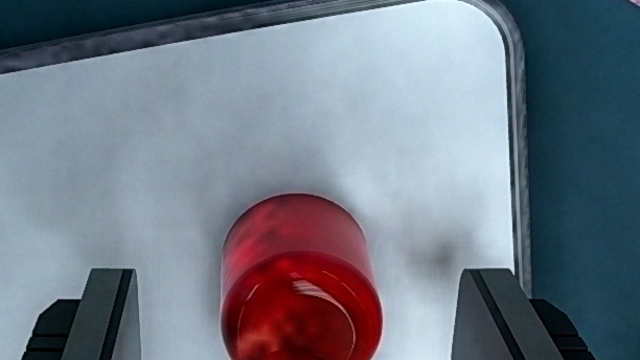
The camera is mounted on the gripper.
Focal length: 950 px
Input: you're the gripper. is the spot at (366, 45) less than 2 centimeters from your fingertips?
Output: No
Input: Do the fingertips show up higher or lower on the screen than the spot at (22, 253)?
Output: Lower
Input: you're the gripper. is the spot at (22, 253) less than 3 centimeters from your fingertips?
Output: No
